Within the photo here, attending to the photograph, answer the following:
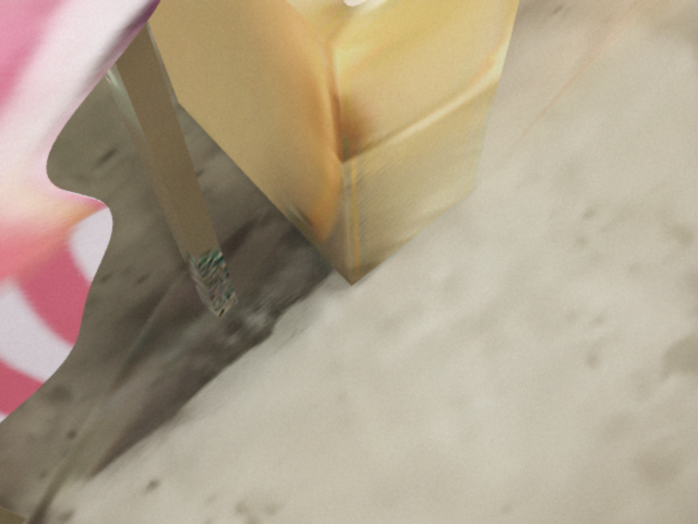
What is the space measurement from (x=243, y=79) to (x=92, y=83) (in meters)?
0.509

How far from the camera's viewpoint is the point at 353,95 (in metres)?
0.895

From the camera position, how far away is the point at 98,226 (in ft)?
2.304

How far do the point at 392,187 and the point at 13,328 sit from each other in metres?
0.579

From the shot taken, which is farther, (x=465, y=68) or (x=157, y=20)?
(x=157, y=20)

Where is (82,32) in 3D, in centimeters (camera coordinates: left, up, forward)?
(16.9, 14.6, 59.0)

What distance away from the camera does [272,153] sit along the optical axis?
122.6 cm

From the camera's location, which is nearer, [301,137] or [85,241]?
[85,241]

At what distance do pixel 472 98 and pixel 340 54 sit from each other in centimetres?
35.3

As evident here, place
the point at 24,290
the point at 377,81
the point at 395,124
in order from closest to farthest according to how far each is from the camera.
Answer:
the point at 24,290 < the point at 377,81 < the point at 395,124

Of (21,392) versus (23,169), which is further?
(21,392)

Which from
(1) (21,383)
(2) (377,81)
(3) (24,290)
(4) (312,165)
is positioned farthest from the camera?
(4) (312,165)

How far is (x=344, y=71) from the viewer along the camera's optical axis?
2.774ft

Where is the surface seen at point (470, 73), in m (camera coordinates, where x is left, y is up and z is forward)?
(-0.139, 0.215, 1.062)

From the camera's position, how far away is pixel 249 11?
3.027 ft

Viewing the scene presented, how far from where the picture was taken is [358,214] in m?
1.166

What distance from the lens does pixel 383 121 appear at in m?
0.992

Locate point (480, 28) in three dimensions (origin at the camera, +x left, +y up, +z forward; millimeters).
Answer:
(-139, 247, 984)

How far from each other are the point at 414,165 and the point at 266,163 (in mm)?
229

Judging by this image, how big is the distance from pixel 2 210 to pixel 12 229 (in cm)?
2.7

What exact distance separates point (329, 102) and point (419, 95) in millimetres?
139

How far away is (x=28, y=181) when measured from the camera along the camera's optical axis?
593 mm

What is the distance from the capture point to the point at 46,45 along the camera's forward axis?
0.576 metres
